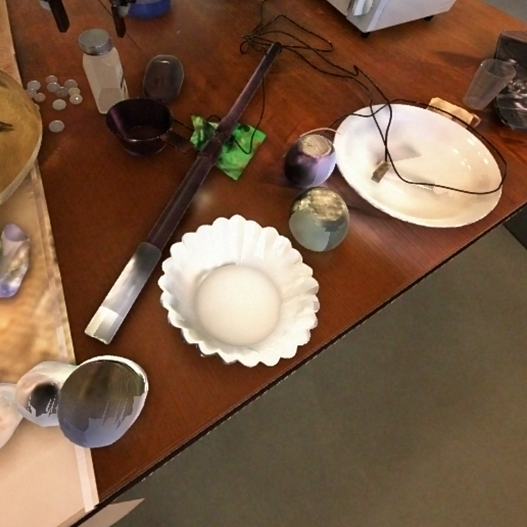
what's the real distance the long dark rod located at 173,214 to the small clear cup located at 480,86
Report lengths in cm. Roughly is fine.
about 53cm

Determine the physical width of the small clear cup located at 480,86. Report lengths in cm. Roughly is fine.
about 5cm

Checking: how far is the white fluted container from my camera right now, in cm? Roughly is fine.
about 38cm

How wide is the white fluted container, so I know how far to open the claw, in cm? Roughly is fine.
about 15cm

